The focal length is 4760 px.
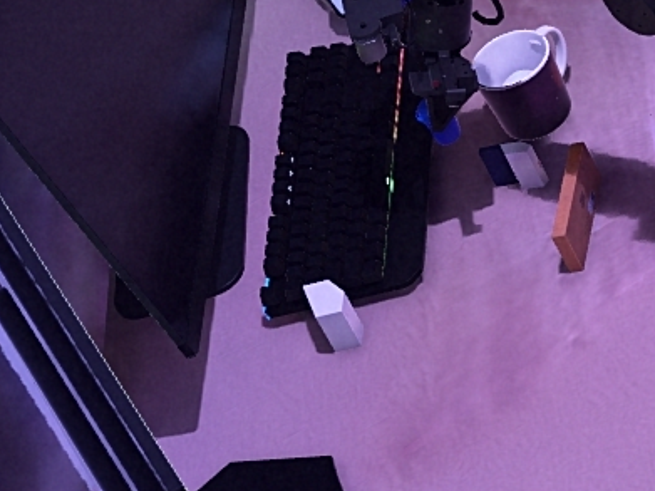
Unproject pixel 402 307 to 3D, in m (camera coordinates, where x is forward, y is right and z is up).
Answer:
(4.396, 0.070, -0.057)

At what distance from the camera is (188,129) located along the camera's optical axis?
14.610 ft

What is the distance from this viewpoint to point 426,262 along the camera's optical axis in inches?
174.37

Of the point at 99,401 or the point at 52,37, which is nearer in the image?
the point at 99,401

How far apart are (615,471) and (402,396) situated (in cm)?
26.4

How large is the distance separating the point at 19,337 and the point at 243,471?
48.0cm

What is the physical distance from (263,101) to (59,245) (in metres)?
0.313

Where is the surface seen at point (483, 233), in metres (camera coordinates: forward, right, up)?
(4.425, 0.145, 0.011)

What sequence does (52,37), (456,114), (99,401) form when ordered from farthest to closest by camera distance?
(456,114) → (52,37) → (99,401)

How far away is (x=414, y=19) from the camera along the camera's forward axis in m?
4.289

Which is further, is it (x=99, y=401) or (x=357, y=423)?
(x=357, y=423)

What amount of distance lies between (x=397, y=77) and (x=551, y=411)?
1.671 feet

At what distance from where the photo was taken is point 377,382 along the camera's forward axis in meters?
4.336

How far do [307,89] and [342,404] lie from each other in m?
0.414

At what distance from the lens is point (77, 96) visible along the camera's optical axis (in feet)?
14.017

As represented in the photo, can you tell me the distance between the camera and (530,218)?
441.3cm

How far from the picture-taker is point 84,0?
4.346 metres

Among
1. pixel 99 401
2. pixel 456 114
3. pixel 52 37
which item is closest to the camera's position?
pixel 99 401

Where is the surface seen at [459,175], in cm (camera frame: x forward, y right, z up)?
(450.0, 12.5, 6.6)

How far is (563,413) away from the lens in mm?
4206

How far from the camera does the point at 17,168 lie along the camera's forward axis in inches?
175.27

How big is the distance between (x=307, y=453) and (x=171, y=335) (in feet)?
0.532
